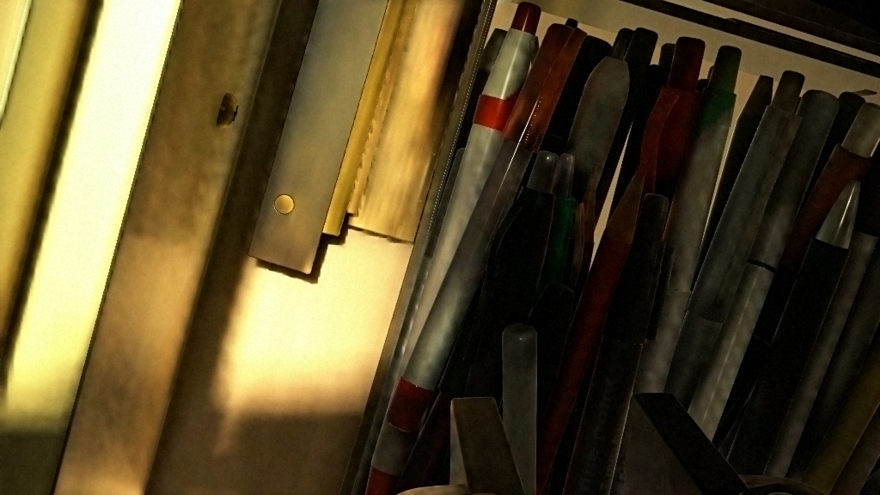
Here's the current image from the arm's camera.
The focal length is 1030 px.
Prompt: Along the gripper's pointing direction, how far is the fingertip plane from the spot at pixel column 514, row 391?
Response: 8 centimetres

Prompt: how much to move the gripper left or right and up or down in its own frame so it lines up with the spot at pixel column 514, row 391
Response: 1 centimetre right; 2 centimetres down

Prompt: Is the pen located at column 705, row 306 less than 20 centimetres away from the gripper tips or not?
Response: yes

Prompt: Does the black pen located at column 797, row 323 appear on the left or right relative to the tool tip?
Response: right

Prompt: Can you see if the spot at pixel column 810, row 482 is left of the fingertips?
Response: no

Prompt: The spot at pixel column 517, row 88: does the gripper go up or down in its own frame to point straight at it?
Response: up

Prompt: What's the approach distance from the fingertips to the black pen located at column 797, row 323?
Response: 9 centimetres

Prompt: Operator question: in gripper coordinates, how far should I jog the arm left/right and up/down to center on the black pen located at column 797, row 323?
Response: 8 centimetres right, 1 centimetre down

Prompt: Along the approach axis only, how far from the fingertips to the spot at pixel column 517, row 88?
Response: 12 centimetres

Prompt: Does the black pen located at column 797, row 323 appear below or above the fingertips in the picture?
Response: above

